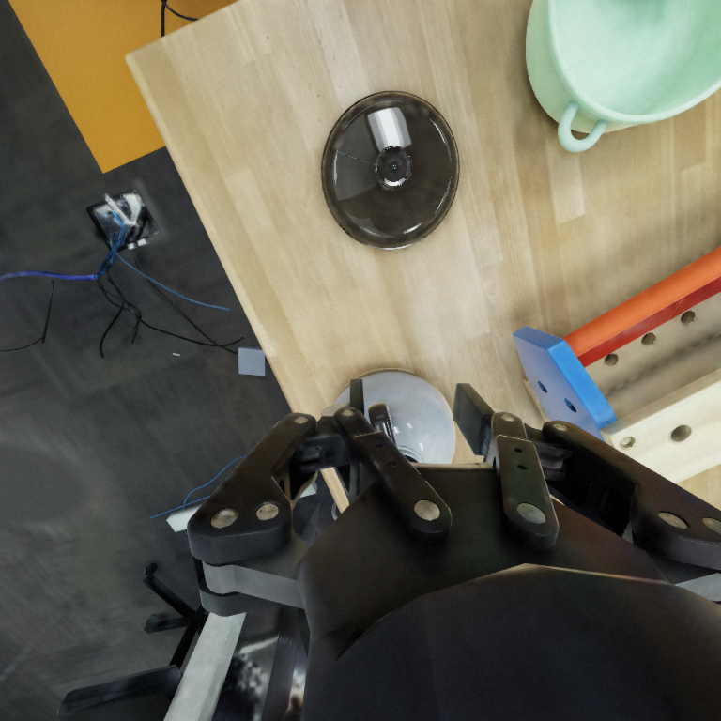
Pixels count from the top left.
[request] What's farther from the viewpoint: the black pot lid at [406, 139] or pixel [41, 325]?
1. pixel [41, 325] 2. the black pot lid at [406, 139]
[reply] 1
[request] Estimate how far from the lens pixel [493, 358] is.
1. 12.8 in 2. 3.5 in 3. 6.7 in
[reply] 1
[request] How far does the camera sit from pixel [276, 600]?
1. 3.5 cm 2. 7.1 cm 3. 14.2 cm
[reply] 2
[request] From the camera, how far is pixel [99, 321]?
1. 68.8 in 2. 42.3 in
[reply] 2
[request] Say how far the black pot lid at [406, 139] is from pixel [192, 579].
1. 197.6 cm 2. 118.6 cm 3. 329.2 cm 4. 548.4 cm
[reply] 1
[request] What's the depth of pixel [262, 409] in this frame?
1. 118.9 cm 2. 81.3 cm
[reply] 1
